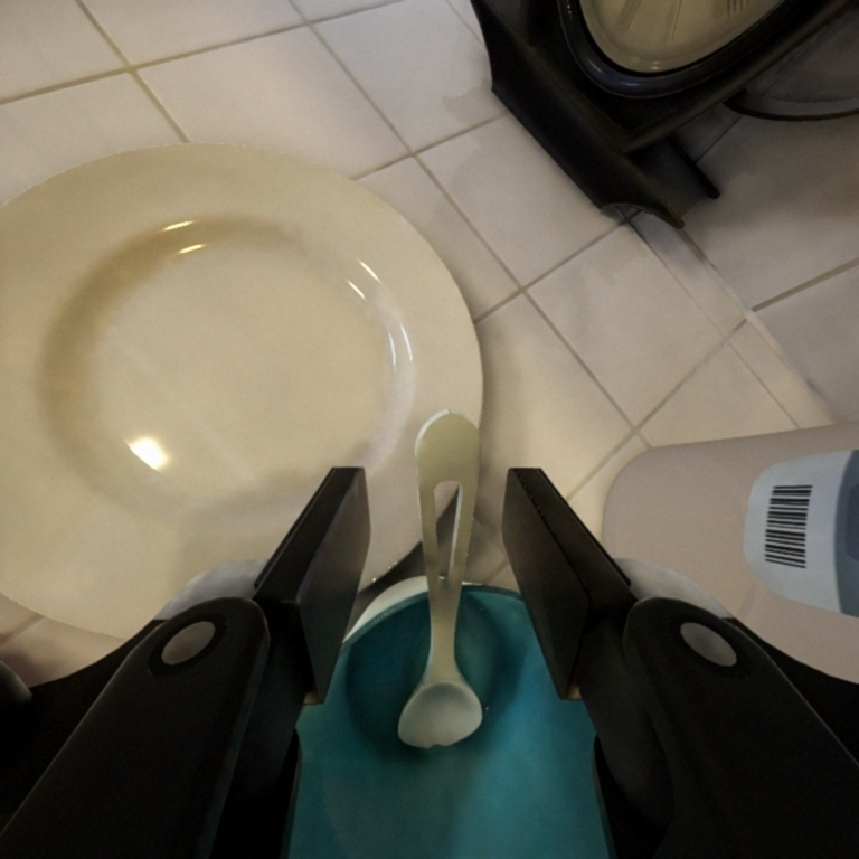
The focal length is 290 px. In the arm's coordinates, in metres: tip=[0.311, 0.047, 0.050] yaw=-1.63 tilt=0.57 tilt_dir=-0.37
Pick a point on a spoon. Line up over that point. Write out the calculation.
Spoon: at (445, 724)
Going straight down, the gripper lands at: (410, 494)
Gap right in the picture ≈ 0.017 m
Gap up in the picture ≈ -0.094 m
Picture right, in the arm's axes = (cos(yaw), sin(yaw)) = (cos(-1.63), sin(-1.63)) = (-0.059, -0.998)
Picture up, in the arm's axes = (-sin(yaw), cos(yaw)) = (0.998, -0.059)
Move = gap right × picture right + gap up × picture up = 0.017 × (-0.059, -0.998) + (-0.094) × (0.998, -0.059) = (-0.095, -0.011) m
Goal = tip + move = (0.311, 0.047) + (-0.095, -0.011) = (0.216, 0.036) m
Distance to move = √((-0.095)² + (-0.011)²) = 0.096 m
Lined up before moving (within 0.02 m)? 0.096 ≥ 0.02, so no
